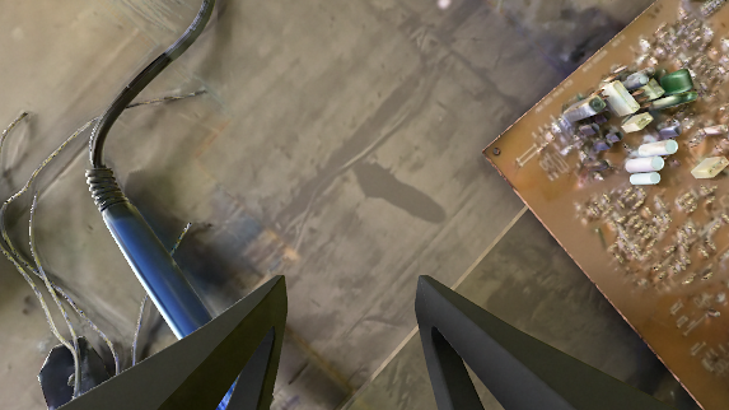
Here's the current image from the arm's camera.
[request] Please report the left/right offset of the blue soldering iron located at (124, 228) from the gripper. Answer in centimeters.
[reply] left 10.6 centimeters
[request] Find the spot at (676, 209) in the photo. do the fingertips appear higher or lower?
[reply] lower
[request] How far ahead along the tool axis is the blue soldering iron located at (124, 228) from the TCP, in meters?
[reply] 0.038 meters
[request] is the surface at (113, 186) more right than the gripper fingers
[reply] no
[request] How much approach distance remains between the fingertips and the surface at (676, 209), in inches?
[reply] 1.9 inches
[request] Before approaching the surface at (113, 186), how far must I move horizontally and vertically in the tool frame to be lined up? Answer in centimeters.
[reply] left 11.7 centimeters, then up 1.9 centimeters
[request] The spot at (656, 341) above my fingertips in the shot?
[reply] no
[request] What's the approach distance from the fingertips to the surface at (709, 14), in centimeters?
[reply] 8.5 centimeters
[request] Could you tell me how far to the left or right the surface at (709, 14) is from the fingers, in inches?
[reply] right 7.1 inches
